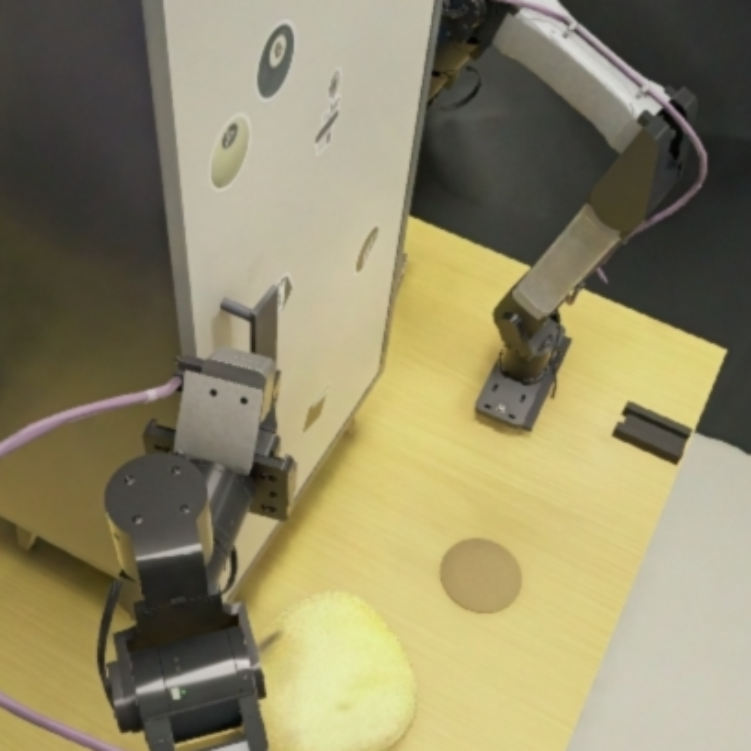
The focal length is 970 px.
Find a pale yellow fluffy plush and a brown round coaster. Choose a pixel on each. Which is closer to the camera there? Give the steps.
Pale yellow fluffy plush: pixel (316, 680), depth ≈ 98.7 cm
Brown round coaster: pixel (469, 566), depth ≈ 120.3 cm
Depths: 98.7 < 120.3
Answer: pale yellow fluffy plush
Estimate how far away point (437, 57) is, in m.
1.066
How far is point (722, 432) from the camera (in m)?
2.267
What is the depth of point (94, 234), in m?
0.587
